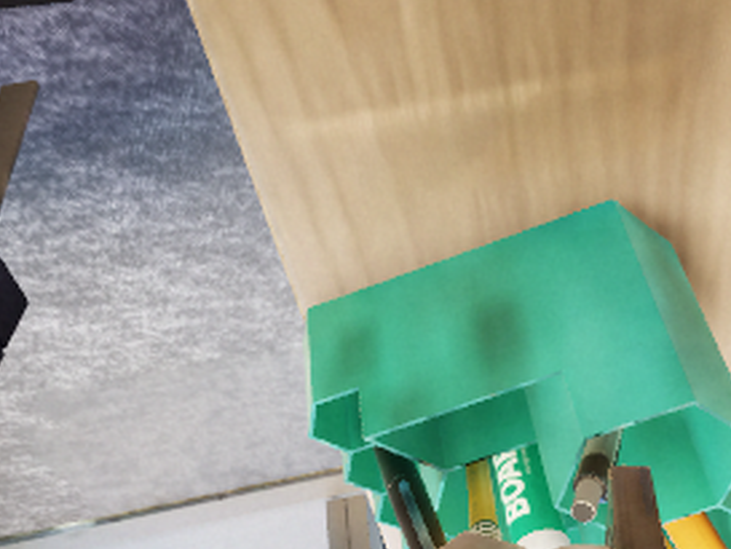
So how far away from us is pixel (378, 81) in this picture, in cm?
Looks like 26.9 centimetres.
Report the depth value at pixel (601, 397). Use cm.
Looks like 24.4 centimetres.
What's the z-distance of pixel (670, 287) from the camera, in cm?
The depth is 27.8 centimetres.
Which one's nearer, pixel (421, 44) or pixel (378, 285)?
That would be pixel (421, 44).
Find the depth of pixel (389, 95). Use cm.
27.2 centimetres, roughly.
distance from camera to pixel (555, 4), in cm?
Roughly 25.8 centimetres from the viewpoint.
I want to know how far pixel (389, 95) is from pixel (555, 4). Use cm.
About 5.0 centimetres, straight-line.
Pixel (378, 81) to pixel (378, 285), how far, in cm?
About 6.9 centimetres apart.
